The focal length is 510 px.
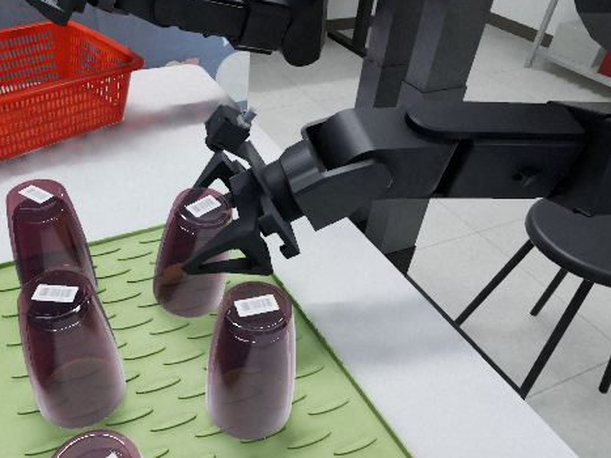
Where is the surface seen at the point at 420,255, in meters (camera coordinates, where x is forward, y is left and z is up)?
(1.832, -0.393, -0.095)

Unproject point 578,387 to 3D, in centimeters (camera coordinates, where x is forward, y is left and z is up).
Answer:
(146.3, -73.1, -43.3)

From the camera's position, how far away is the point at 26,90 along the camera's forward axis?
652 mm

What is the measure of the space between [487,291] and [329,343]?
3.420 ft

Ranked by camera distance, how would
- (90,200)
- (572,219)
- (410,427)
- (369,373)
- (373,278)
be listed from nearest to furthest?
(410,427)
(369,373)
(373,278)
(90,200)
(572,219)

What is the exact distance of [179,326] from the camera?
0.499 metres

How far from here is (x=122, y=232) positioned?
610mm

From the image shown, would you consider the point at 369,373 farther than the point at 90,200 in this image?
No

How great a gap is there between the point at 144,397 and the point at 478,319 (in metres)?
1.364

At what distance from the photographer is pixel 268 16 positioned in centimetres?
82.4

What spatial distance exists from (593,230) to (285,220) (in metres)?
1.028

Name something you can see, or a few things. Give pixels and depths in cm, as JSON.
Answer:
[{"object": "glass", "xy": [182, 240], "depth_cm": 44.0}]

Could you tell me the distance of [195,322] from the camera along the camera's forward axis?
1.672ft

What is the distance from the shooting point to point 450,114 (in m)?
0.445

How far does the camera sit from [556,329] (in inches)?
49.26

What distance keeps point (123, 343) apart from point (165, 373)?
0.180ft

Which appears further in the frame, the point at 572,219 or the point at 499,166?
the point at 572,219

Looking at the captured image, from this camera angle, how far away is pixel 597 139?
457 mm
